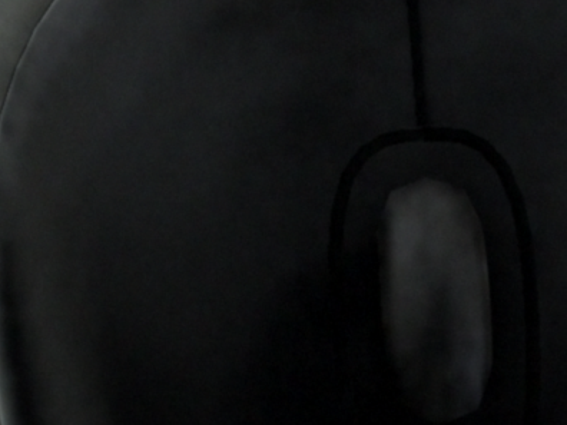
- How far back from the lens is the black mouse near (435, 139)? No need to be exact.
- ~3 inches
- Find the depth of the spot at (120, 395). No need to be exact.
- ~3 inches
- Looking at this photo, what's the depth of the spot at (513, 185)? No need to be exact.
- ~3 inches
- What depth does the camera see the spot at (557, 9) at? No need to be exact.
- ~3 inches
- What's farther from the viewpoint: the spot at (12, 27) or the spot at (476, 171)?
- the spot at (12, 27)
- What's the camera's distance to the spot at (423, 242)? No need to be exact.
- ~3 inches
